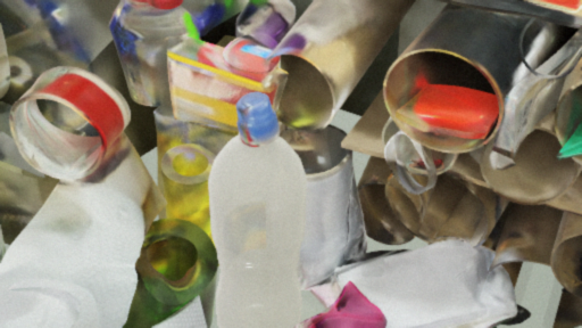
**Question:** Is it the water bottle at (265, 180) or point (463, 256) that's farther from the camera?
**Answer:** point (463, 256)

**Question:** The water bottle at (265, 180) to the tape roll at (50, 141), how far? Measure in centimetres. Leave out the unit.
**Answer:** 22.7

**Question:** Need depth of the tape roll at (50, 141) from the camera. Measure in centimetres. Leave out the unit.
**Answer:** 81.9

**Question:** Which of point (437, 245) or point (19, 103) is the shorter distance from the camera?
**Answer:** point (19, 103)

**Question:** Need depth of point (313, 23) from the camera. Measure in centimetres. Leave out the unit.
**Answer:** 77.9

**Question:** Say how far point (19, 103) is from point (313, 23). Measure in centimetres. Leave out the unit.
**Answer:** 25.2

